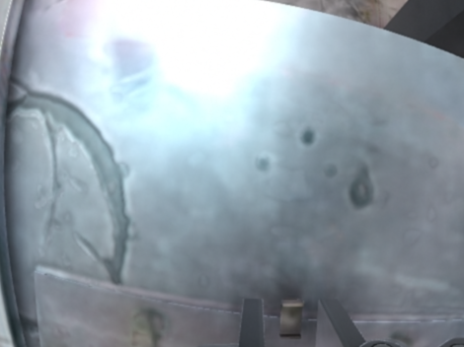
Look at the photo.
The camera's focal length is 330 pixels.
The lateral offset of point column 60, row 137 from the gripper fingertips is 9.2 cm left.
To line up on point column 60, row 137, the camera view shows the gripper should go up.
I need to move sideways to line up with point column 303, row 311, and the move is 0.6 cm right.
